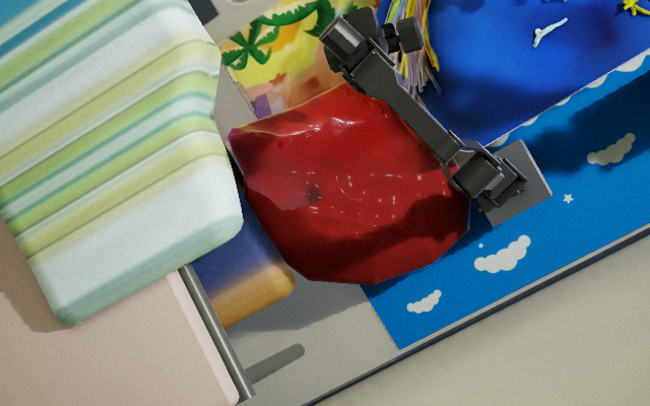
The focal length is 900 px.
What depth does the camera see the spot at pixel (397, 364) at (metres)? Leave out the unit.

2.06

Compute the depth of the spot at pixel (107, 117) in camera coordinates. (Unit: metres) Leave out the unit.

1.81

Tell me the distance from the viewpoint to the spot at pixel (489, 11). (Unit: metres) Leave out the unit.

1.93

